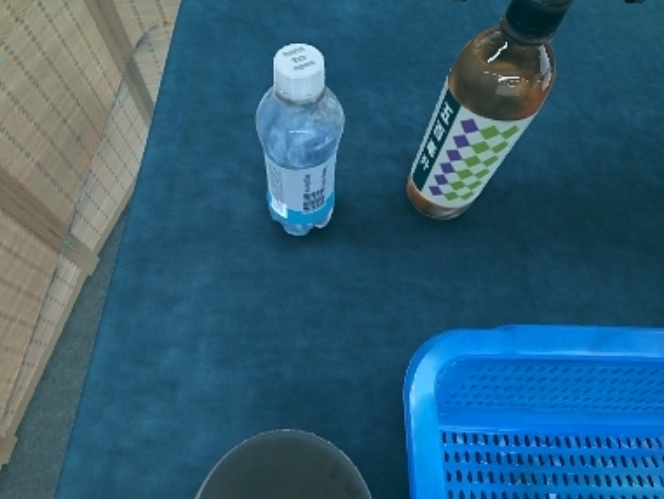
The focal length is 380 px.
- What is the direct line distance between the clear water bottle at pixel (293,182) and the brown tea bottle at pixel (501,110)? I need it in centimetres.
- It's about 14.4 cm.
- Depth of the brown tea bottle at pixel (501,110) from the viewer? I need it in centimetres.
- It's about 24.7 cm away.
- How far off is the clear water bottle at pixel (293,182) from whoever took this picture? I need it in centimetres.
- It's 27.9 cm away.
- Compute the depth of the point at (607,81) in camera coordinates. I need it in centimetres.
- Roughly 47.7 cm.
- Depth estimate for the point at (412,293), please. I need it in centimetres.
- 33.8 cm, roughly.
- closest to cam between the point at (332,149) and the point at (290,213)?
- The point at (332,149), it seems.
- Now find how far the point at (412,293) is from the point at (108,129). I need it in centimetres.
- ~109.7 cm
